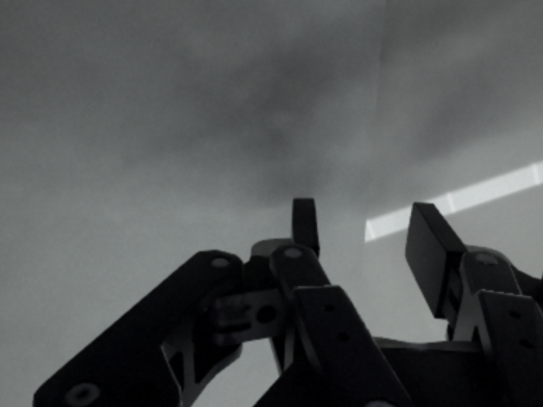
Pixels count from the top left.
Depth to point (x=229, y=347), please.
It's 5.0 inches away.
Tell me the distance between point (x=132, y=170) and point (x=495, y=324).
Roughly 5.4 inches in a straight line.
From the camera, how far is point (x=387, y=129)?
Looks like 7.2 inches.
